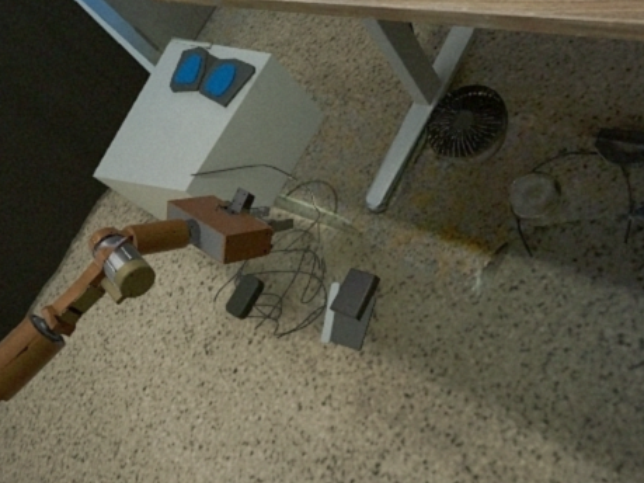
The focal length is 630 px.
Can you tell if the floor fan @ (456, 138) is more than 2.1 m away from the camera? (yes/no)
no
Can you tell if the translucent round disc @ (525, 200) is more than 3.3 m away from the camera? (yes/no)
no
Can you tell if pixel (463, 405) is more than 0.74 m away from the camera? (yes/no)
yes
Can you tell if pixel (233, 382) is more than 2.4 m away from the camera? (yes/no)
no
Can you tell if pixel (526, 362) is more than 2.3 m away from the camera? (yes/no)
no
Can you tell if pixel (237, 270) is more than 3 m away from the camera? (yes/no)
no
